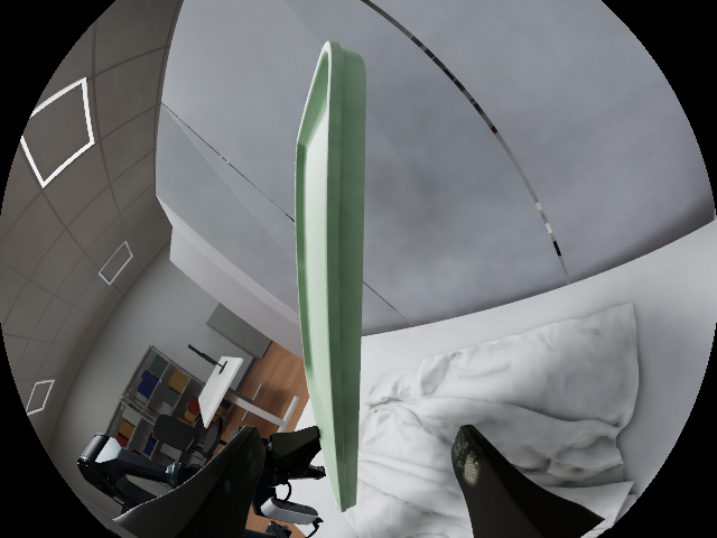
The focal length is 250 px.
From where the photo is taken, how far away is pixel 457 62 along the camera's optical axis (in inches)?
7.89

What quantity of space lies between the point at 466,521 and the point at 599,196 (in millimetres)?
507

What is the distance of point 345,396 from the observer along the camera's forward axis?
114 mm

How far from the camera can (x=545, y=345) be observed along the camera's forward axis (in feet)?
1.02

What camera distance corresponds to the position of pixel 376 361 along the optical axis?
630 millimetres

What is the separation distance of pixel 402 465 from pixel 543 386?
0.26 metres

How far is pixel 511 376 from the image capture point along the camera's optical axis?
0.33 metres

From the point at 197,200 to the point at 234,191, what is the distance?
185mm

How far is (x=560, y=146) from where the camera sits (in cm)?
21.9

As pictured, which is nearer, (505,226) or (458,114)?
(458,114)

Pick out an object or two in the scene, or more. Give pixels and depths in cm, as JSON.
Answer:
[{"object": "green tray", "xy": [329, 202], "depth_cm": 8.7}]

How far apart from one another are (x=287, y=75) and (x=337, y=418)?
15.77 inches

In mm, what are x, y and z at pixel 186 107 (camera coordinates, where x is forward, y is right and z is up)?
(361, -364, 343)

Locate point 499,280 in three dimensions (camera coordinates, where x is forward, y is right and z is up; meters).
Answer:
(0.417, 0.264, -0.022)

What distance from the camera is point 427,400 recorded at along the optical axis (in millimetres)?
410

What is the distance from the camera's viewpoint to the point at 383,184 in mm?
367

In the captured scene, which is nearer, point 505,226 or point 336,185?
point 336,185

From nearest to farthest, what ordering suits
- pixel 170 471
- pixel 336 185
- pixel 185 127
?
pixel 336 185 < pixel 170 471 < pixel 185 127
